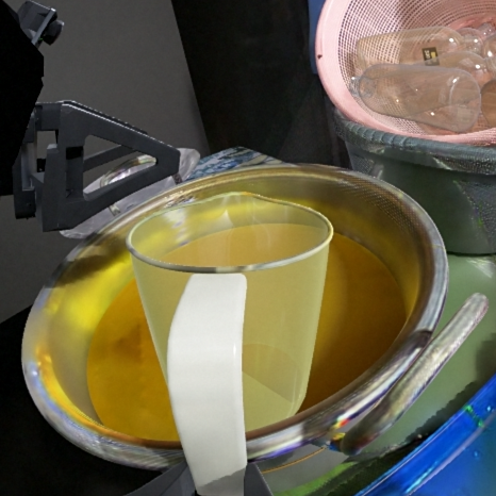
Tell me how far into the scene the clear empty plastic bottle at (426, 86) sits, measured from the camera. 254 mm
With respect to the gripper, is the clear empty plastic bottle at (426, 86) located on the left or on the right? right
vertical offset, wrist-cam image, gripper line to the clear empty plastic bottle at (426, 86) 217 mm up
